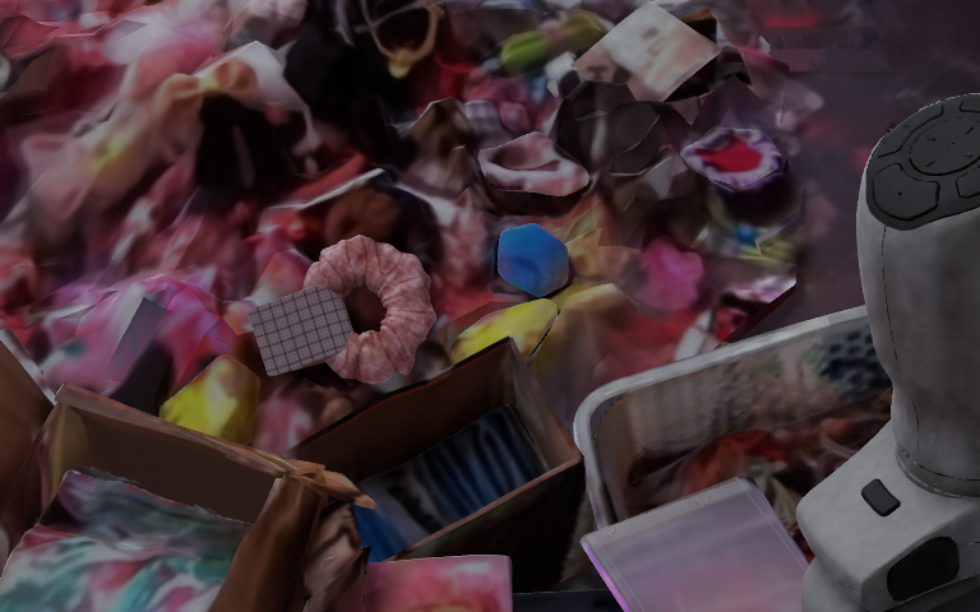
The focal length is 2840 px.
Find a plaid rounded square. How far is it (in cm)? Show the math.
Location: (291, 341)
Opposite edges: (257, 344), (428, 290)
Size in the image = sqrt((428 - 257)^2 + (344 - 290)^2) = 179 px
True size: about 10.2 cm
Distance from the camera = focal length * true size / size in the image = 2840 * 10.2 / 179 = 161.8 cm
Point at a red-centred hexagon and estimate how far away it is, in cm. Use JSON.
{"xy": [745, 152], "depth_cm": 169.0}
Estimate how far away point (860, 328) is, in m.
1.532
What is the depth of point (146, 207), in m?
1.669
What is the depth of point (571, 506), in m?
1.490
